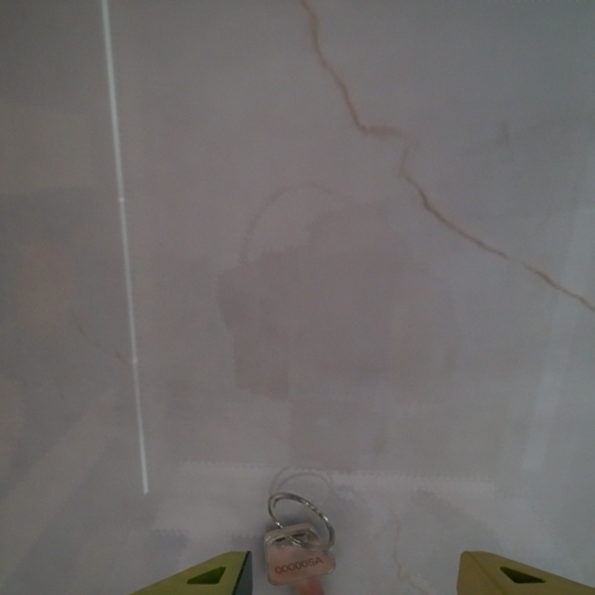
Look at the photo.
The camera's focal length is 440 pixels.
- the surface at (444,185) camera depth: 4.3 inches
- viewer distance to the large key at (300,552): 5.6 inches
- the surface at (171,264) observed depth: 4.7 inches
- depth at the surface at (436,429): 5.1 inches
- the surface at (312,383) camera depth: 5.0 inches
